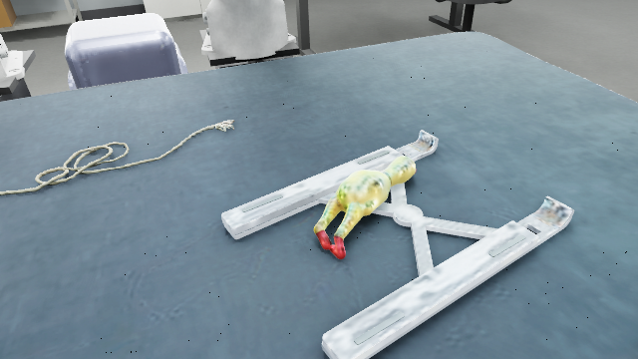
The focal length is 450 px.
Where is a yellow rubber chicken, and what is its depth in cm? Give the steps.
Position in the image: (361, 197)
Endpoints: (342, 182), (374, 209)
Apparent span = √((374 - 342)² + (209 - 182)²) = 42 px
Physical span ≈ 4.0 cm
Distance = focal length × physical span / apparent span = 450 × 4.0 / 42 = 42.9 cm
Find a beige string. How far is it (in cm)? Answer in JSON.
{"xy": [64, 169], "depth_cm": 53.5}
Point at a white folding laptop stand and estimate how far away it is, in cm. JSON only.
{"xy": [455, 271], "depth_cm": 36.3}
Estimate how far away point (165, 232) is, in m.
0.440
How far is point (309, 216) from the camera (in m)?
0.453
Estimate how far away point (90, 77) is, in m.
0.896
